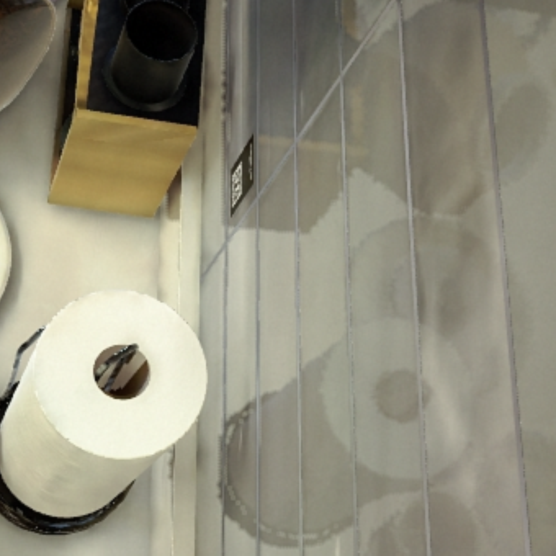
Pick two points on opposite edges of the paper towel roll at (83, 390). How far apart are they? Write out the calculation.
Real size ≈ 12.5 cm
Edges: (36, 343), (153, 461)
Size in the image = √((153 - 36)² + (461 - 343)²) = 166 px
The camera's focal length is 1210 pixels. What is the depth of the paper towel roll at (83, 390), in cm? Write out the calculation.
Distance = focal length · real size / size in the image = 1210 · 12.5 / 166 = 91.1 cm
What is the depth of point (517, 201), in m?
0.57
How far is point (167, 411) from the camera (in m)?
0.92
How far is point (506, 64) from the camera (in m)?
0.60
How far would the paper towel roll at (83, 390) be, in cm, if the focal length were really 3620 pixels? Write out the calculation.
Distance = focal length · real size / size in the image = 3620 · 12.5 / 166 = 272.6 cm
